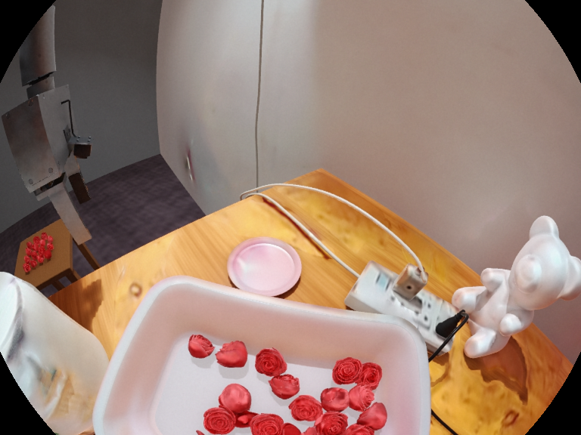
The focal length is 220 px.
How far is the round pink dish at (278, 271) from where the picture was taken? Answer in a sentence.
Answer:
The depth is 30.7 centimeters.
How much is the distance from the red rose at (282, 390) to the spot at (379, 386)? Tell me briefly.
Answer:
About 11.3 centimeters apart.
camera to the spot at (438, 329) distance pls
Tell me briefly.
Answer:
21.4 centimeters.
